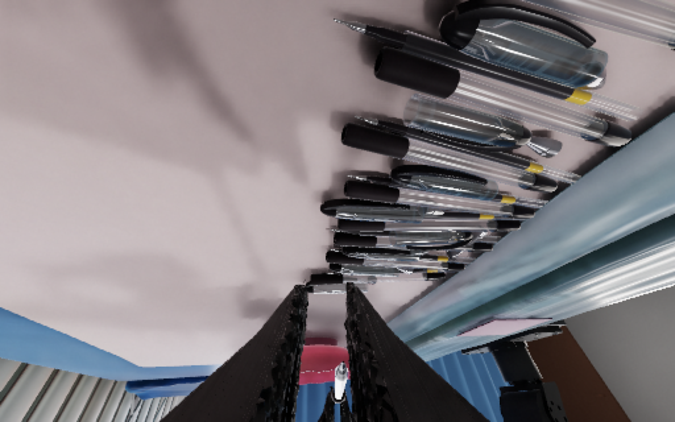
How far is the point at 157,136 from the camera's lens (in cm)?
9.3

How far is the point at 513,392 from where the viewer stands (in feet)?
1.326

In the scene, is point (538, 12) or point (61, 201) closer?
point (538, 12)

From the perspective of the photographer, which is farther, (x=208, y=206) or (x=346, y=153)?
(x=208, y=206)

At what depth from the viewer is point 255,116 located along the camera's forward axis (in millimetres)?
90

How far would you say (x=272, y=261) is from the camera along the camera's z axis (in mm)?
180

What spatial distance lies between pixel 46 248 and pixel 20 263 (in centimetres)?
3.5

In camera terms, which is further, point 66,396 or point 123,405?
point 123,405

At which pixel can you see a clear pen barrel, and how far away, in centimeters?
[422, 199], 12.1 centimeters

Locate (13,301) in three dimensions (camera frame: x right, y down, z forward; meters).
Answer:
(-0.290, 0.081, 0.199)

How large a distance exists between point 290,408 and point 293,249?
109mm

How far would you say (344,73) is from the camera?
81 millimetres

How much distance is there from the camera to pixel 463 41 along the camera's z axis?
67 mm

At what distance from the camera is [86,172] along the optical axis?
0.341 ft

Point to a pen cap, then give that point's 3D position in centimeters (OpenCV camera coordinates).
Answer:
(471, 20), at (3.8, -5.5, 6.4)

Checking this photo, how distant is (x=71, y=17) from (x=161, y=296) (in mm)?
223

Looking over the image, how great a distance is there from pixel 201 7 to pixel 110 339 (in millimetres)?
438

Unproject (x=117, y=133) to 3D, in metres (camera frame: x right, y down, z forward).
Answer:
(-0.090, -0.032, 0.091)

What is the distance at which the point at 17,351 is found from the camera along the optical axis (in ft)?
1.061
